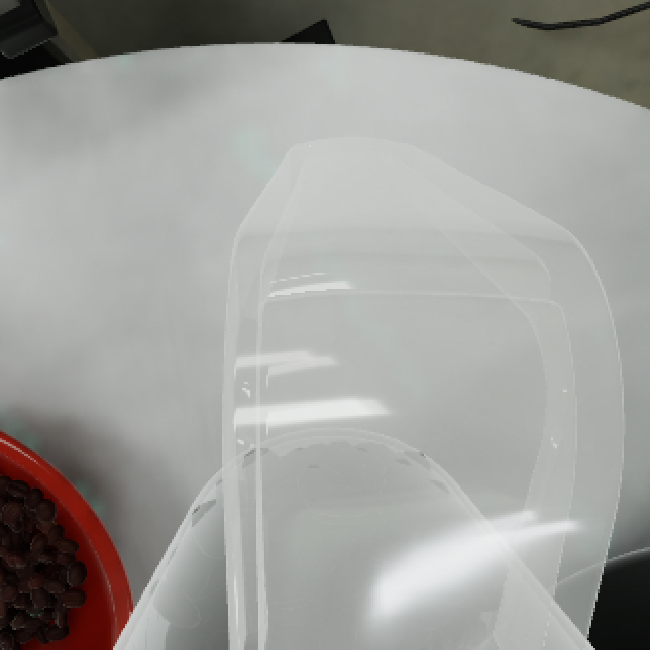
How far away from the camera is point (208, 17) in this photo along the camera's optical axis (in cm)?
92.7

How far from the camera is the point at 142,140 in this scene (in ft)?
0.790

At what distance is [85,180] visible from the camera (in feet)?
0.789

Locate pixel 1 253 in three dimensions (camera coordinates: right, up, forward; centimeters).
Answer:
(-13.2, 2.4, 24.0)

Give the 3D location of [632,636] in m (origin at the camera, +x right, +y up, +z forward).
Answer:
(0.101, -0.107, 0.189)

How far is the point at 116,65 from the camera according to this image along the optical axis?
239 mm

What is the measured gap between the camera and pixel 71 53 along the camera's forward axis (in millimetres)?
290

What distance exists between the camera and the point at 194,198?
243mm

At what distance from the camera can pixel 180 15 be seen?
92.5 centimetres

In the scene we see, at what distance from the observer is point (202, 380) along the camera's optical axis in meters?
0.246

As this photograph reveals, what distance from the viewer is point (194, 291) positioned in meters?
0.244

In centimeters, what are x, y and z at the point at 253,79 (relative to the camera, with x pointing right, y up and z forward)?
(-2.9, 8.5, 24.2)
